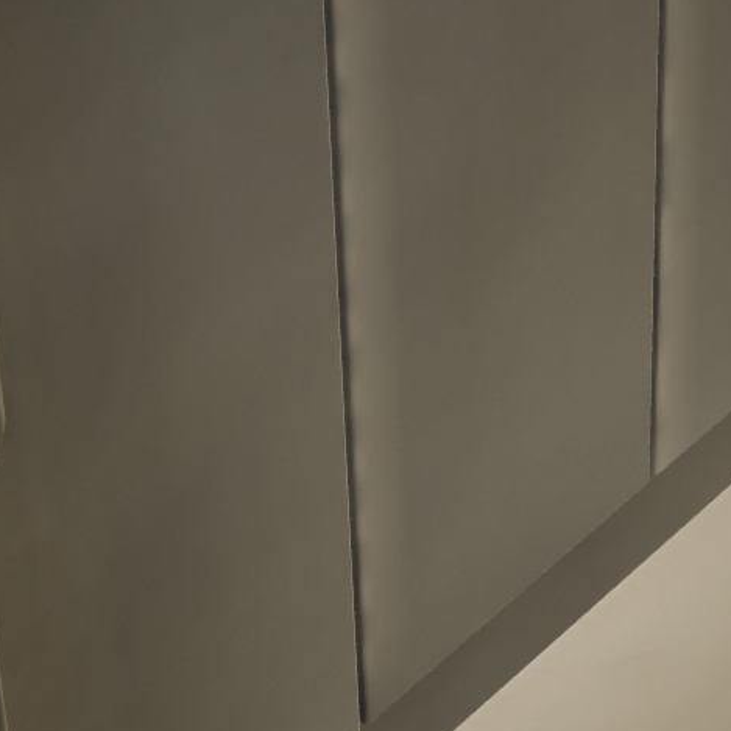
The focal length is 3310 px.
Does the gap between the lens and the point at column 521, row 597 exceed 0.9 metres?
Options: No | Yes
Yes
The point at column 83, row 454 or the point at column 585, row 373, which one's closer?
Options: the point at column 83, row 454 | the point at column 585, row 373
the point at column 83, row 454
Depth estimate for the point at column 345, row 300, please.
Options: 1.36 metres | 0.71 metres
1.36 metres
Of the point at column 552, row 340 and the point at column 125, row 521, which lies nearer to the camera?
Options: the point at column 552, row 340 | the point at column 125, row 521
the point at column 125, row 521
